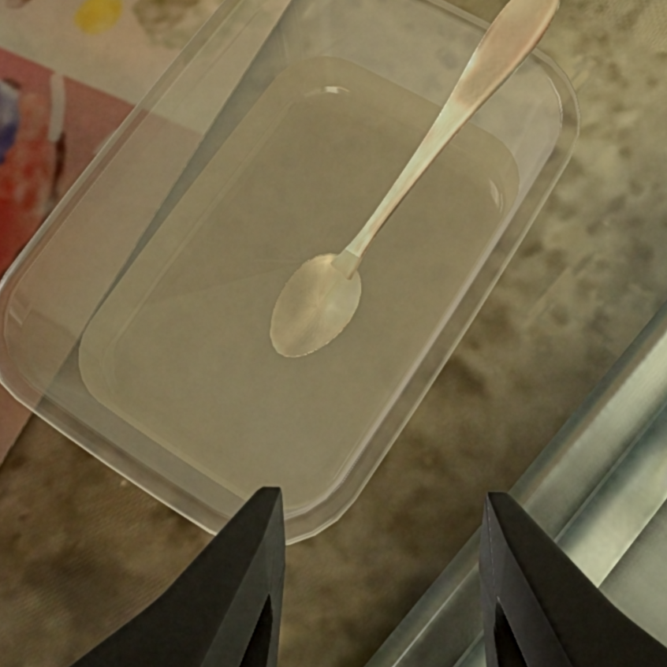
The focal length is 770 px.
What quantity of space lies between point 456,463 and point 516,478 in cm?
1.8

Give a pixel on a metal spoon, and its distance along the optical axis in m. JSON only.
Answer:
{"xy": [527, 9], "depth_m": 0.202}

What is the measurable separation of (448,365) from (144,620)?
17.5cm

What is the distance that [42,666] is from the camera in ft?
0.719

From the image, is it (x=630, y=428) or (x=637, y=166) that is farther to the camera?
(x=637, y=166)

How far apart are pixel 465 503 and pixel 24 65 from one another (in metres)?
0.217

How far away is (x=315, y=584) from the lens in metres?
0.220

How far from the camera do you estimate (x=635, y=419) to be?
215 mm

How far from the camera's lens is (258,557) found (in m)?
0.088

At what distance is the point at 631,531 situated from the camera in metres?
0.197

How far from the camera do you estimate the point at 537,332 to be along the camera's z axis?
0.239 m

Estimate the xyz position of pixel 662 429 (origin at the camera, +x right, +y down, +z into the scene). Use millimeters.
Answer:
(89, 26, 205)

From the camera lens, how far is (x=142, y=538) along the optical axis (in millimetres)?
228

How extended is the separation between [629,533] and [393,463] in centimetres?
6.8

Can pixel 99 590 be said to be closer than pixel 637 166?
Yes

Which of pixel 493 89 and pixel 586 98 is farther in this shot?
pixel 586 98

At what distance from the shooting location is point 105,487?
23.3 cm

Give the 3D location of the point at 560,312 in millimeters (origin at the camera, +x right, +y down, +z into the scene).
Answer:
(71, -7, 240)
